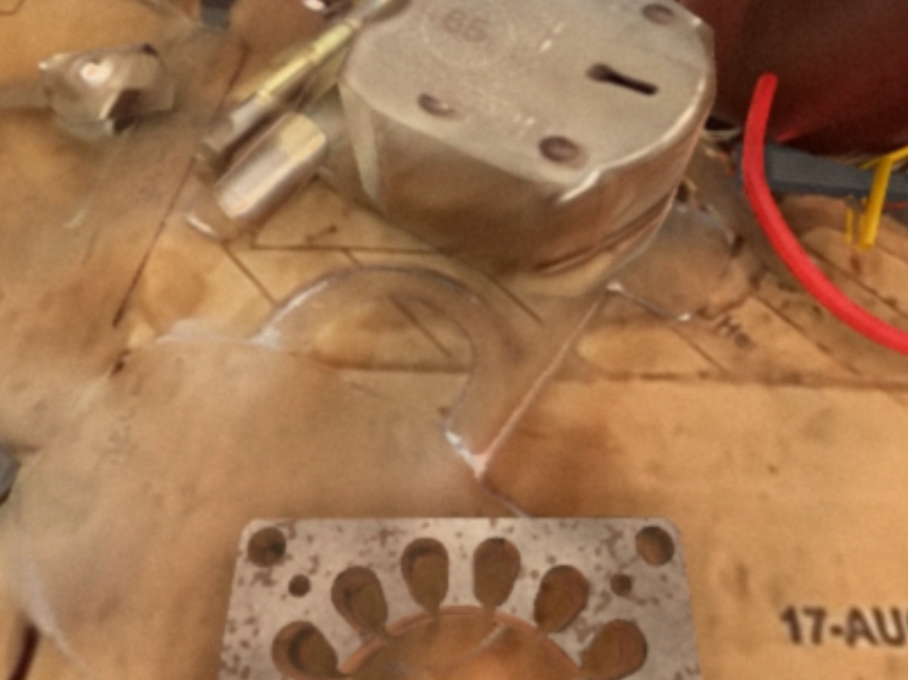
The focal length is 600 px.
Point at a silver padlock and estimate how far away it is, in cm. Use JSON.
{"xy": [512, 124], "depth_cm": 11.6}
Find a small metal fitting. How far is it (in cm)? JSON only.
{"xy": [125, 75], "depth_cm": 15.5}
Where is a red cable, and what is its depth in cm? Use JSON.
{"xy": [800, 269], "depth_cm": 13.1}
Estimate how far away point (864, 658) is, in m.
0.108
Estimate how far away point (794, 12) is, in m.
0.139
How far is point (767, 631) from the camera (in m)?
0.110
